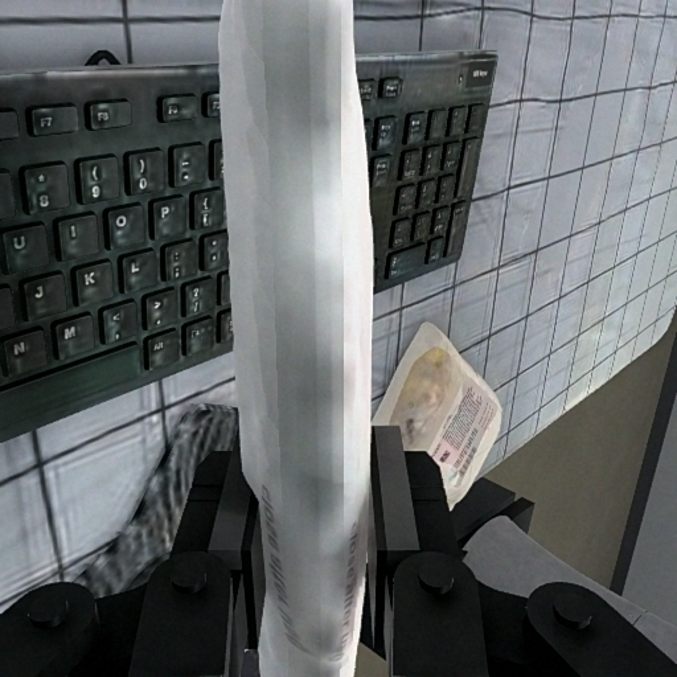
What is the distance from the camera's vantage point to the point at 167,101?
0.837ft

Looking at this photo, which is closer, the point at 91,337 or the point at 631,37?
the point at 91,337

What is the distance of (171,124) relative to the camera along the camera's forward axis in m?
0.263

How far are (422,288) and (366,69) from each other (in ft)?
0.545

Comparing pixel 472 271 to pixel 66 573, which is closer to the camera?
pixel 66 573

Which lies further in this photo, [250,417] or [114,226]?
[114,226]

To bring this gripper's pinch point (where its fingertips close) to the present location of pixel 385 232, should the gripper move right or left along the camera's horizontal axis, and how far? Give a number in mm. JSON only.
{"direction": "right", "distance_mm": 29}

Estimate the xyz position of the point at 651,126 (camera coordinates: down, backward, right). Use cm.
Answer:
(-19.7, -66.8, 29.1)

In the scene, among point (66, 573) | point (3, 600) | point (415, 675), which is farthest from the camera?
point (66, 573)

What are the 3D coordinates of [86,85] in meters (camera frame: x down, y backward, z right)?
(-0.082, -0.234, -0.082)

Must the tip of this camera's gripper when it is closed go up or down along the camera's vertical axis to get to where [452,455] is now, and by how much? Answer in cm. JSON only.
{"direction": "down", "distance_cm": 5.0}

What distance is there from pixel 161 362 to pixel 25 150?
0.106 m

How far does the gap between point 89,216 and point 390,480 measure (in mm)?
171

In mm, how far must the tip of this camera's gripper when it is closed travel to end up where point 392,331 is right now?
313

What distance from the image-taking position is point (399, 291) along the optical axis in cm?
44.4

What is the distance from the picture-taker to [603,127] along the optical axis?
591mm

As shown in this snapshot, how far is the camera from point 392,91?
345 mm

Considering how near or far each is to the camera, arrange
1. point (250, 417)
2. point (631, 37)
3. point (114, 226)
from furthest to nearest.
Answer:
point (631, 37) > point (114, 226) > point (250, 417)

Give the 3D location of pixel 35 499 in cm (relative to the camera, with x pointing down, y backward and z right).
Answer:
(6.6, -29.3, -12.4)

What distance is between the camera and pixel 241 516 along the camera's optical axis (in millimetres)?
117

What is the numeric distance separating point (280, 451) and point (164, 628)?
0.029m

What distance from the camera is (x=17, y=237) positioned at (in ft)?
0.767

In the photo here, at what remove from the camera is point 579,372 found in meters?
0.726

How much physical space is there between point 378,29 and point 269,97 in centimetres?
29.5

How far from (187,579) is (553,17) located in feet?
1.580

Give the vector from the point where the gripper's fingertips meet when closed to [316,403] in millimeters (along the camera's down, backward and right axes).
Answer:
(-19, 38, 1)

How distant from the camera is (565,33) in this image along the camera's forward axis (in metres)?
0.498
